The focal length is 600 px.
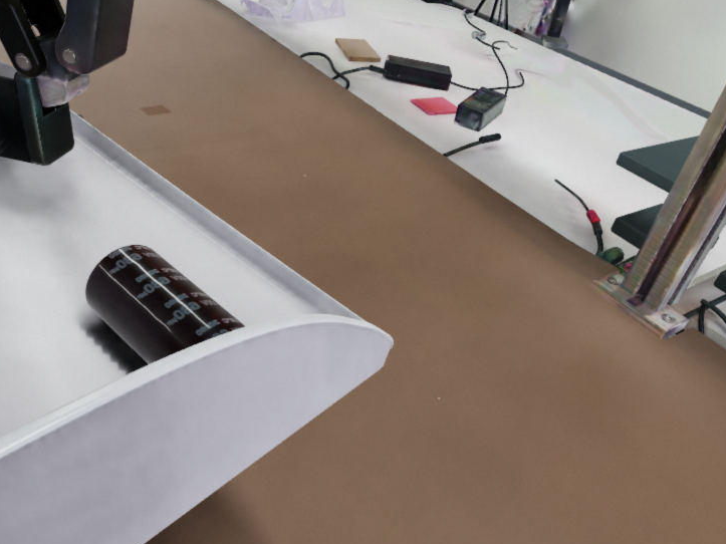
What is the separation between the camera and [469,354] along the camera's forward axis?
0.470 meters

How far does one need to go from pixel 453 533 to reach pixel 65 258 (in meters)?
0.252

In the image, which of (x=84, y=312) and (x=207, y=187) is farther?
(x=207, y=187)

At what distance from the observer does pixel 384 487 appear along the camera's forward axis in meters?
0.362

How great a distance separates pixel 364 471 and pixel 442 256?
0.261 metres

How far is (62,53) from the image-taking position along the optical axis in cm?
21.4

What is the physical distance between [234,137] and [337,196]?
0.164 m

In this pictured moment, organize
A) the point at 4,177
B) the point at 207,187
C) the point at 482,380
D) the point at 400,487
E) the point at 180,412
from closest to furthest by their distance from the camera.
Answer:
the point at 180,412 → the point at 4,177 → the point at 400,487 → the point at 482,380 → the point at 207,187

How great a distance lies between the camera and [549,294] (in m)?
0.555

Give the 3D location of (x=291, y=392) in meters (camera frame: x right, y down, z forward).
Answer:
(-0.022, 0.037, 0.186)

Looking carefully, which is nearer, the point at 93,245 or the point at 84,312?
the point at 84,312

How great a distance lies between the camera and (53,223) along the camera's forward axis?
0.884ft

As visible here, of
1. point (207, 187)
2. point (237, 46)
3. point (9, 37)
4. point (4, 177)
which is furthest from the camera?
point (237, 46)

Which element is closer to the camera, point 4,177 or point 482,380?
point 4,177

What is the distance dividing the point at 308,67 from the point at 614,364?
666 millimetres

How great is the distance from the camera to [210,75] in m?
0.856

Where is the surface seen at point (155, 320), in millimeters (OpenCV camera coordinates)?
(-67, 16, 196)

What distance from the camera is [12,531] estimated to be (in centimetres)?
12.1

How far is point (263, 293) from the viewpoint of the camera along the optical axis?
259 millimetres

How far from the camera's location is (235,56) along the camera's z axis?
938 millimetres

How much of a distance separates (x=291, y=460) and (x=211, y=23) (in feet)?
2.973

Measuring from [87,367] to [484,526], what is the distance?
247 millimetres

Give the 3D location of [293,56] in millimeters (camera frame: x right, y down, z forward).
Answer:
(-111, -346, 974)
